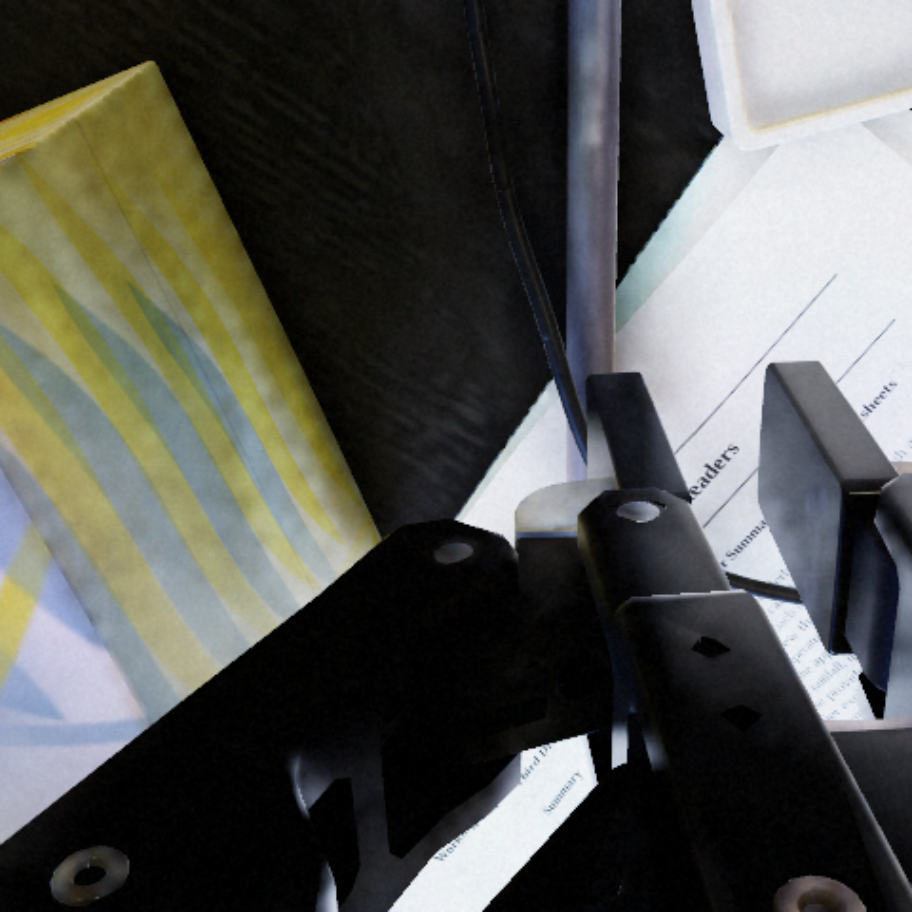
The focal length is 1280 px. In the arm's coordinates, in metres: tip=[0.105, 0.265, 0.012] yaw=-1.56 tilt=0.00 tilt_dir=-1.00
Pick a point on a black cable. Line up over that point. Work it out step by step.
Black cable: at (487, 67)
Where the gripper would land: (617, 254)
Error right in the image ≈ -0.025 m
Error up in the image ≈ 0.036 m
Image right, in the arm's axes = (cos(yaw), sin(yaw)) = (cos(-1.56), sin(-1.56)) = (0.011, -1.000)
Image up, in the arm's axes = (-sin(yaw), cos(yaw)) = (1.000, 0.011)
Move = error right × image right + error up × image up = -0.025 × (0.011, -1.000) + 0.036 × (1.000, 0.011) = (0.036, 0.025) m
Goal = tip + move = (0.105, 0.265) + (0.036, 0.025) = (0.141, 0.290) m
Distance to move = √(0.036² + 0.025²) = 0.044 m
Lined up already (within 0.02 m)? 0.044 ≥ 0.02, so no
